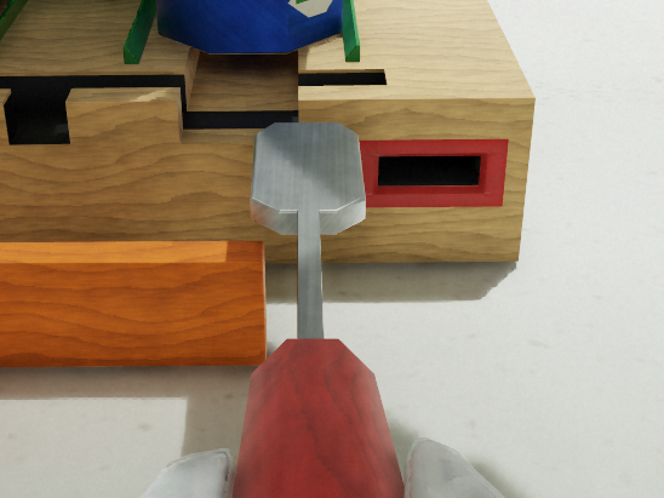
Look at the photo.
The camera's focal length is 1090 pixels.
Operator: closest to cam between the spot at (502, 196) and the spot at (634, 196)? Return JSON.
Robot: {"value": "spot at (502, 196)"}
Operator: distance from camera to the spot at (368, 285)? Give it in millimetres. Return JSON.
Robot: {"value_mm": 295}
Operator: At what distance from the camera does the spot at (498, 7) appear? Give it in millimetres. Return JSON.
Robot: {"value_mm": 498}
Operator: What's the camera depth reading for the spot at (424, 299)? Give it in millimetres. Return JSON.
Robot: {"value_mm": 289}
Operator: Could you check if the spot at (166, 305) is closer to the camera than 600 millimeters? Return JSON.
Robot: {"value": true}
Operator: Tell me how far into the scene the spot at (373, 224) sits, measured from the camera. Give it in millimetres. Return JSON.
Robot: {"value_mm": 296}
Operator: What's the 3D distance the spot at (424, 299) to the spot at (502, 196)? Give it in millimetres. Return JSON.
Robot: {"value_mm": 35}
Operator: The spot at (634, 196) from the spot at (498, 7), distance? Give it in millimetres. Return JSON.
Robot: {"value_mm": 185}
